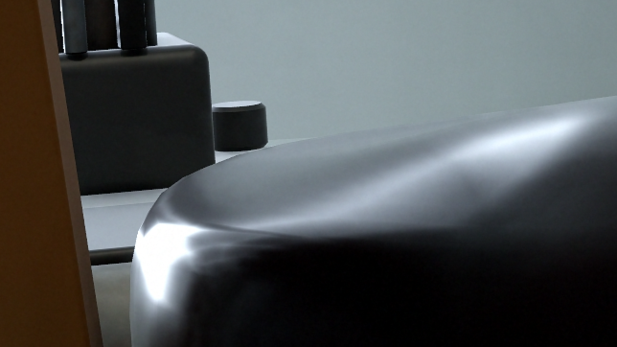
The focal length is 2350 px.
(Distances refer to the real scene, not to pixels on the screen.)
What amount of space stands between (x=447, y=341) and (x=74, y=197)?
0.176m

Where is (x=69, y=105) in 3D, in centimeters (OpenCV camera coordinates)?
(-14.2, -4.0, 139.3)

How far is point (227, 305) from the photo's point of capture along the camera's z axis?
2.676ft

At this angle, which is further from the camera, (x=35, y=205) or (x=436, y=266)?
(x=35, y=205)

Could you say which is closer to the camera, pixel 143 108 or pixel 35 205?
pixel 35 205

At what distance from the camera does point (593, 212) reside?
2.680ft

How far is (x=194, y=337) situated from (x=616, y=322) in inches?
5.98

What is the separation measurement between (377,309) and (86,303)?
0.143m

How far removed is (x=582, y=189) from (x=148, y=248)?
0.586ft

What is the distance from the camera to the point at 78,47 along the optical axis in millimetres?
1389

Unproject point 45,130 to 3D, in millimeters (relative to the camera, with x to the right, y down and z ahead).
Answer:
(-95, -15, 853)

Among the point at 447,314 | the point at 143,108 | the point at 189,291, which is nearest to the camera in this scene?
the point at 447,314

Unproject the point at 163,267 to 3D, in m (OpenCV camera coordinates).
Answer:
(-0.054, 0.035, 0.872)

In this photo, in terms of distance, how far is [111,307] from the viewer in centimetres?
113.8

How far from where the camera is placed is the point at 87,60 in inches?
54.89

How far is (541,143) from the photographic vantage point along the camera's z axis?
86.7cm

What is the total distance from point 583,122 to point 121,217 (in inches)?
17.07

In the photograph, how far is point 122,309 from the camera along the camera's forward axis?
113.8 cm

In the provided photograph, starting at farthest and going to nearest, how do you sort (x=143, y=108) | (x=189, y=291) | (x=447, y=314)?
(x=143, y=108), (x=189, y=291), (x=447, y=314)

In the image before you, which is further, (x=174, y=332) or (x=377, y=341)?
(x=174, y=332)

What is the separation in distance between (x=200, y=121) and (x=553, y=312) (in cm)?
65.6

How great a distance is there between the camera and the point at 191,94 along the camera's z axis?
140.7 centimetres

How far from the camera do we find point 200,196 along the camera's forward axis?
3.070 feet
